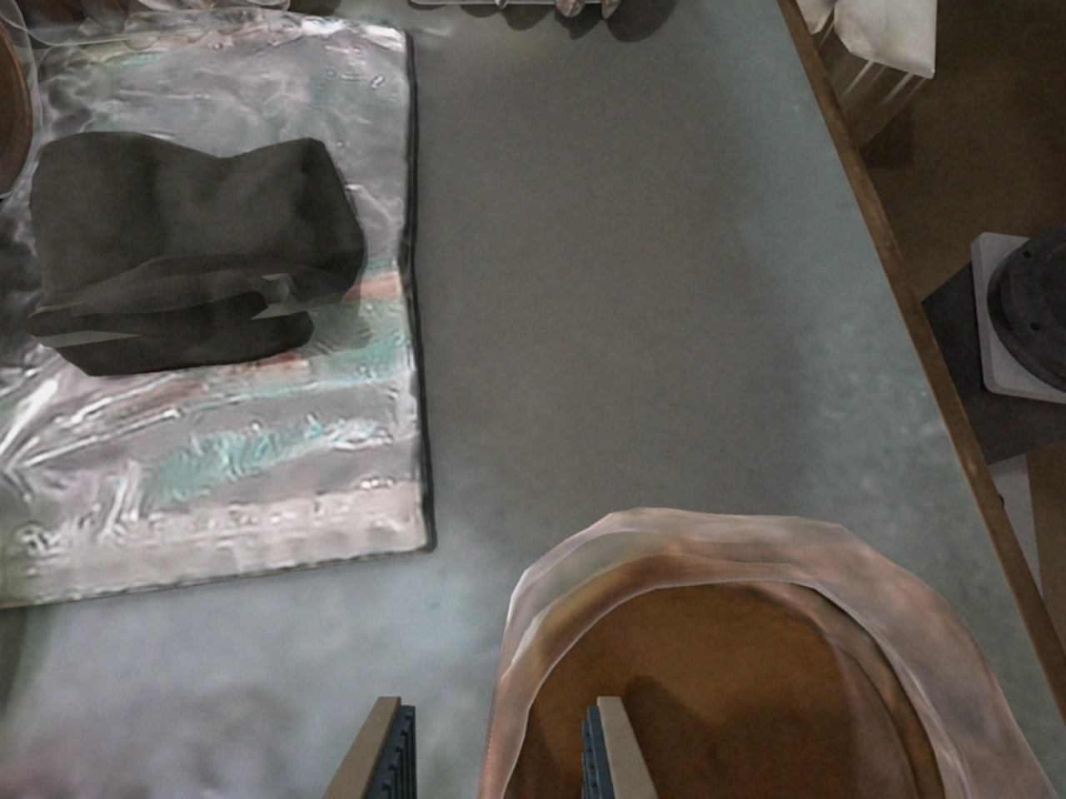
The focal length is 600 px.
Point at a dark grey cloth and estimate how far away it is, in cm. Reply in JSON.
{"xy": [227, 245], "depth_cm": 26.0}
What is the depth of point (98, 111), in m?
0.321
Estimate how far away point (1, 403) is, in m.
0.261
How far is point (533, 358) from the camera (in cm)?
27.8
